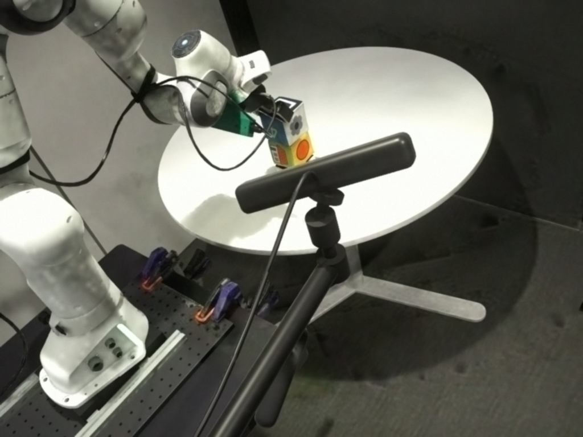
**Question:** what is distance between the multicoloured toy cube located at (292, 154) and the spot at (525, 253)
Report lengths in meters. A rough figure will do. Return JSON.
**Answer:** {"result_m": 1.1}

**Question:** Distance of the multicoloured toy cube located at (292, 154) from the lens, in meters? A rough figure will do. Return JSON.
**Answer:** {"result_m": 1.3}

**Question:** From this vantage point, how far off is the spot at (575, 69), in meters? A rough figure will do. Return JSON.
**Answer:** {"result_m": 1.6}

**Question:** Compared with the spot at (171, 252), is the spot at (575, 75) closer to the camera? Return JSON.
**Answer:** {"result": false}

